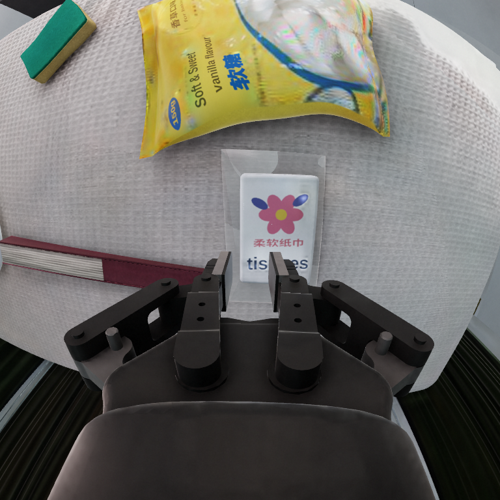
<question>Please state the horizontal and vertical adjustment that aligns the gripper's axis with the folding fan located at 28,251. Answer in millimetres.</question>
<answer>Left 287 mm, then down 19 mm</answer>
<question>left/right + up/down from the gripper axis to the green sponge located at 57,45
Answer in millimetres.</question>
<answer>Left 214 mm, then up 227 mm</answer>
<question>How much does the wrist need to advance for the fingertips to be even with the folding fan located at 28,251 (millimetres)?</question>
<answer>Around 73 mm</answer>
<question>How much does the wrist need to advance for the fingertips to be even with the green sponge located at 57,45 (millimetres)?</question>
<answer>Around 72 mm</answer>
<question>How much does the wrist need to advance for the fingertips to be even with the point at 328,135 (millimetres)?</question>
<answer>Around 96 mm</answer>
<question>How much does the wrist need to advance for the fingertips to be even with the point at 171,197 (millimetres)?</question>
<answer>Around 95 mm</answer>
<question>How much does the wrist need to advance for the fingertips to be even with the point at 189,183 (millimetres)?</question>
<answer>Around 94 mm</answer>
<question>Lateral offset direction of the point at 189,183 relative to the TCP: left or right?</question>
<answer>Left</answer>
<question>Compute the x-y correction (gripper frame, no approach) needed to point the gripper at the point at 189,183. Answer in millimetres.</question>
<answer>Left 59 mm, then up 46 mm</answer>
